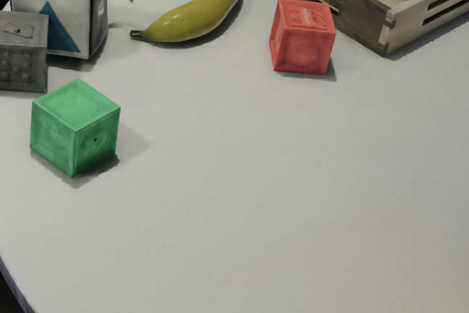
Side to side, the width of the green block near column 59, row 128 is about 8.6 cm.
